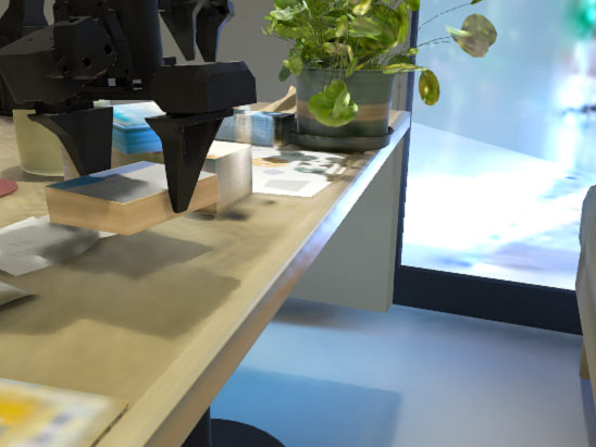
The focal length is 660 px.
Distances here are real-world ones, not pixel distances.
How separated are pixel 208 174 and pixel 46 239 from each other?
0.438 feet

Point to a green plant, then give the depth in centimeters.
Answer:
(347,103), 70.5 centimeters

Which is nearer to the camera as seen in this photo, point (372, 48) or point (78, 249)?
point (78, 249)

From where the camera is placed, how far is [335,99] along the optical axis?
27.95 inches

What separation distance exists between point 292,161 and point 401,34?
0.773ft

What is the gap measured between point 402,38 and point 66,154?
46.2 centimetres

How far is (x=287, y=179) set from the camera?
70.9 centimetres

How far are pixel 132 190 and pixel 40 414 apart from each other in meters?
0.195

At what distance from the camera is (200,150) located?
454 millimetres

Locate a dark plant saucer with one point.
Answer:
(311, 140)

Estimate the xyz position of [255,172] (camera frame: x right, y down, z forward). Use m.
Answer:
(-0.048, -0.057, 0.740)

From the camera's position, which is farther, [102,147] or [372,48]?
[372,48]

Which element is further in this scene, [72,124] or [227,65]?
[72,124]

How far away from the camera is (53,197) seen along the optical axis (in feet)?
1.486

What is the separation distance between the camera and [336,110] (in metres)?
0.700

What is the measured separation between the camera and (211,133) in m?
0.457

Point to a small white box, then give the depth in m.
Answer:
[126, 201], 0.425 m

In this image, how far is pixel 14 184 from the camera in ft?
2.171

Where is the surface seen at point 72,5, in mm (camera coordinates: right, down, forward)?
(-145, -140, 428)

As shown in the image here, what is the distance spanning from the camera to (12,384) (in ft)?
1.028
